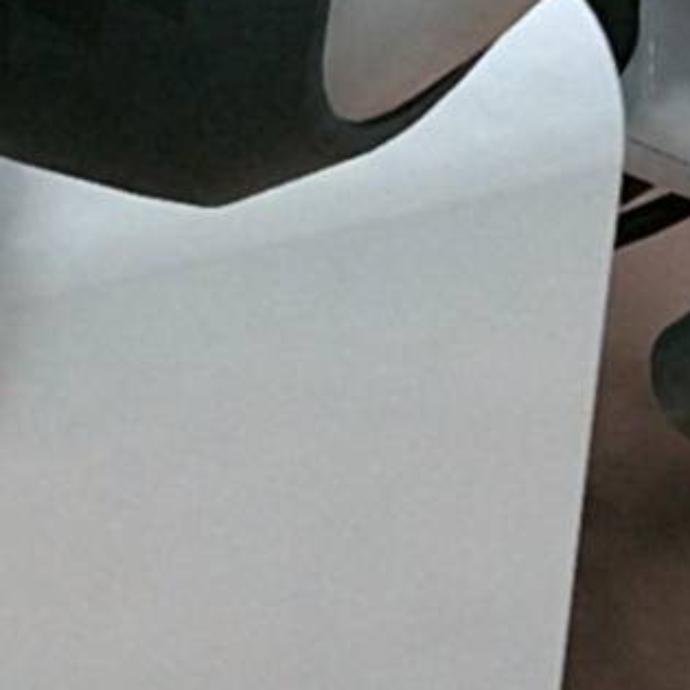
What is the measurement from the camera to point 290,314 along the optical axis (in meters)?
0.640

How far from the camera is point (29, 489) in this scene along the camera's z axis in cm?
63.5

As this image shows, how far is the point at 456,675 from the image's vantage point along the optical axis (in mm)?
689

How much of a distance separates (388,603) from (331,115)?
0.262 meters

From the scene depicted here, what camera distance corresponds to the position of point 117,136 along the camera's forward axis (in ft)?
1.346

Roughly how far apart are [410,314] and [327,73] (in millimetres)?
237

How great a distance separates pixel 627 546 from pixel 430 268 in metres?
0.432

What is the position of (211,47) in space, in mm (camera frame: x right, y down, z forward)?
(-10, -23, 399)

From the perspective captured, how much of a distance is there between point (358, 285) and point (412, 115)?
0.203 meters

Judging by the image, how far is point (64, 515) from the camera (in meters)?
0.641

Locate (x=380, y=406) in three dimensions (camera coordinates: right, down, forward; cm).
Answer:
(0.4, 0.8, 65.5)

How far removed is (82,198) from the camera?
619mm

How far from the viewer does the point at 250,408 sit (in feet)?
2.117

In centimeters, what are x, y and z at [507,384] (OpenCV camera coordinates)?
(2.1, 0.5, 66.4)

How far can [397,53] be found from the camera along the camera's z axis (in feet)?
1.364

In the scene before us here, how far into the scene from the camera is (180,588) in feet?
2.153
